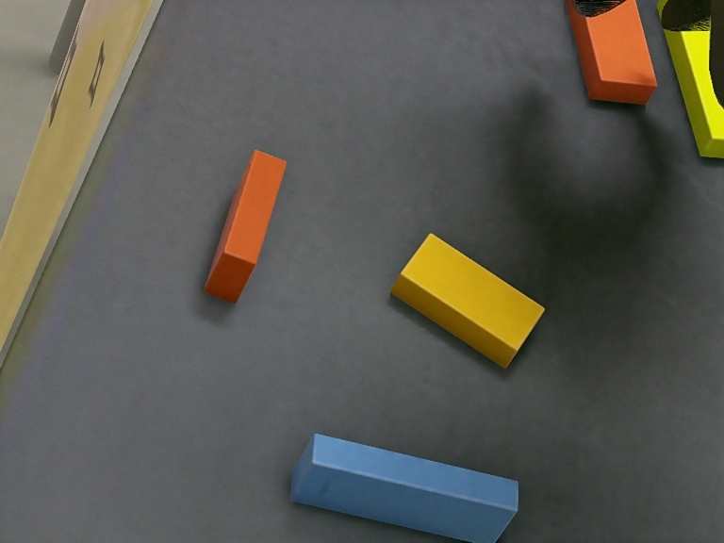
Estimate the camera's range to the spot at pixel <661, 171>. Use cm. 124
Estimate how far from the lens the golden yellow block at pixel <484, 325> is. Use cm. 113
Estimate depth: the red-orange block at pixel <243, 240>. Use cm. 110
What's the range from the camera to the blue block at pixel <409, 505> (cm)? 107
In this picture, how far from the camera is the spot at pixel <305, 339> (cm)? 112
